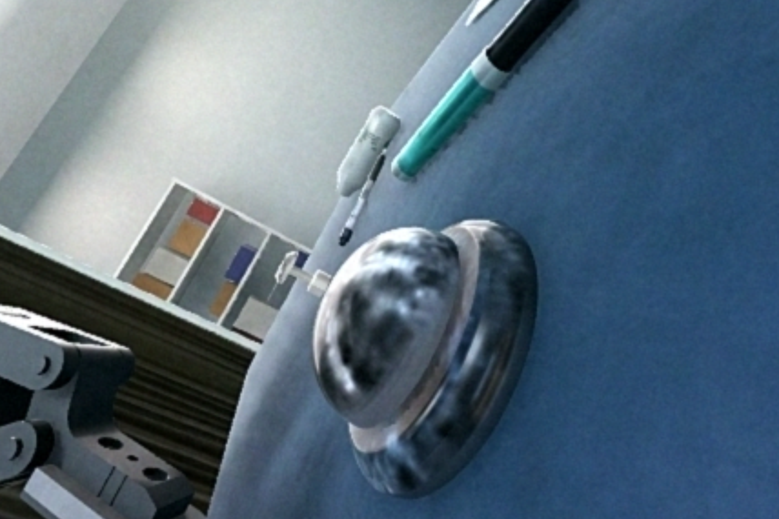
### When you look at this photo, can you tell me which of the two, the dome shaped call bell at pixel 383,345 or the white bottle at pixel 374,135, is positioned farther away from the camera that took it?
the white bottle

### The dome shaped call bell at pixel 383,345 width, in inches? Round it. Don't use digits.
two inches

